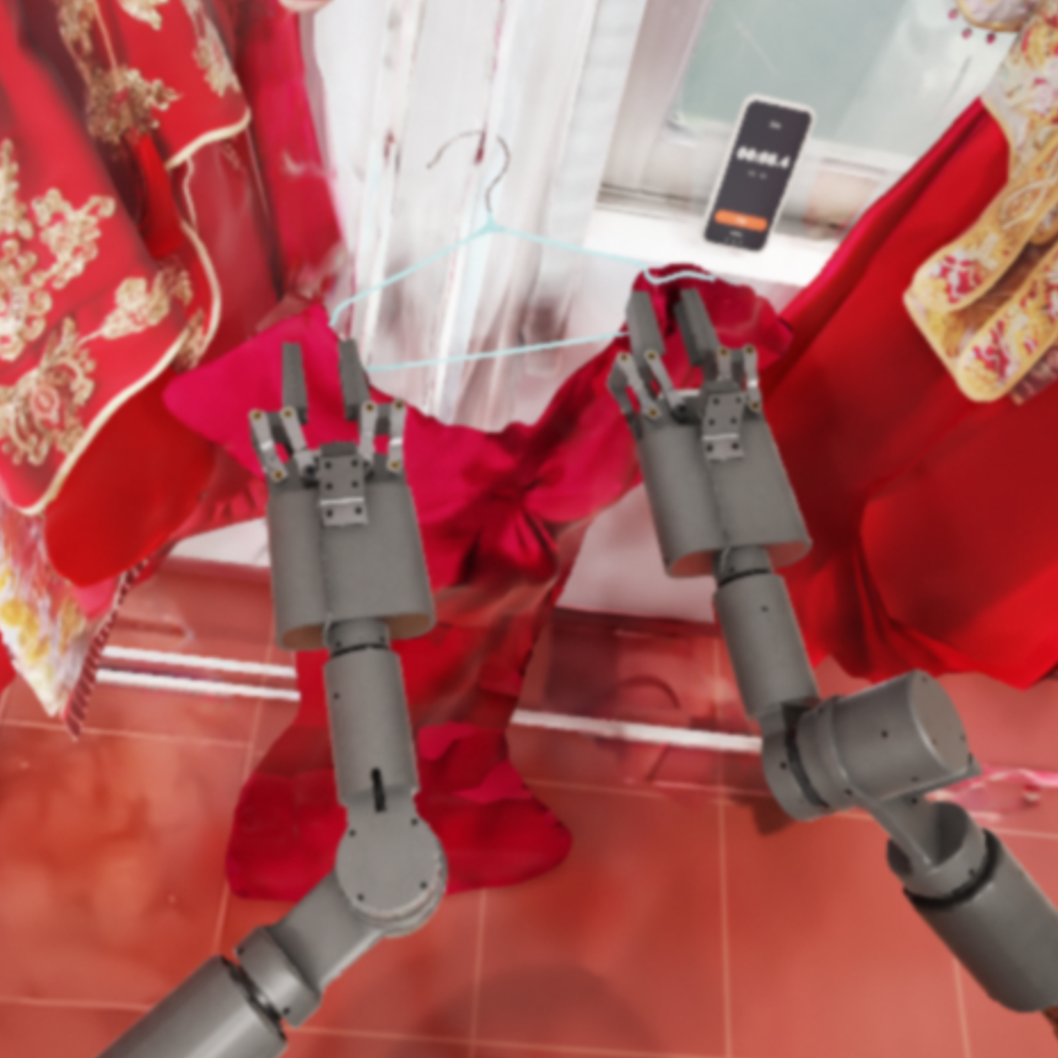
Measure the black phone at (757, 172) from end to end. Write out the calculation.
Physical size: about 16.8 cm
Edge pixels: (732, 250), (782, 100)
Apparent size = sqrt((782 - 732)^2 + (250 - 100)^2) = 158 px
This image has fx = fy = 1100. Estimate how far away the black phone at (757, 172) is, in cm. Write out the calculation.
Distance from the camera = focal length * physical size / apparent size = 1100 * 16.8 / 158 = 117.0 cm
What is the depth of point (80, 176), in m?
0.613
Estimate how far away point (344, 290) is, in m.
1.172
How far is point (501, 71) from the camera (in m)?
0.602
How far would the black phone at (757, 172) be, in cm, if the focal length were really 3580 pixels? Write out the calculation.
Distance from the camera = focal length * physical size / apparent size = 3580 * 16.8 / 158 = 380.7 cm
